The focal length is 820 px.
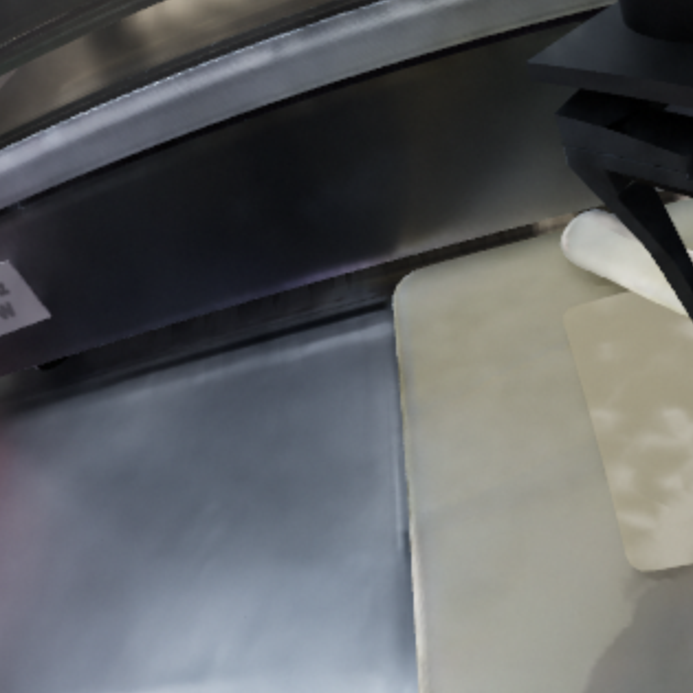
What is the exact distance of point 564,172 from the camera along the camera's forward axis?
33.8 cm

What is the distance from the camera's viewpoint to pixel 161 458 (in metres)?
0.360

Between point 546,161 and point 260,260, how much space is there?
13.5 centimetres

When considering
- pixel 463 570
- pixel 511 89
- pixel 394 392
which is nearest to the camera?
pixel 463 570

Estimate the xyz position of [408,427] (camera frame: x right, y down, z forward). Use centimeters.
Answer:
(2.3, 3.0, 30.3)

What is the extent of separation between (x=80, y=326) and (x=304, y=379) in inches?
4.74

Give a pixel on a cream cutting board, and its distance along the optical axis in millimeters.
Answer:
(581, 658), 214 millimeters

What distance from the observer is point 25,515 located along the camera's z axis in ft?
1.190

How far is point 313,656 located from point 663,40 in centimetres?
21.6

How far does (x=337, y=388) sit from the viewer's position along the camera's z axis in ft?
1.165

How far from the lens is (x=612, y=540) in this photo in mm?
239

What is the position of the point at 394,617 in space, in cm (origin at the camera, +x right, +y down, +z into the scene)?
(1.7, 8.9, 26.1)

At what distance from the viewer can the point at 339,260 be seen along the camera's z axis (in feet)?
1.213

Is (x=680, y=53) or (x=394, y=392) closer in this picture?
(x=680, y=53)

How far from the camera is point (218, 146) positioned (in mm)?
332

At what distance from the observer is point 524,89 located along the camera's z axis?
1.028 ft

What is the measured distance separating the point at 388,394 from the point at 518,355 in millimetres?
60

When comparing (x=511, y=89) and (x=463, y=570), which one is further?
(x=511, y=89)
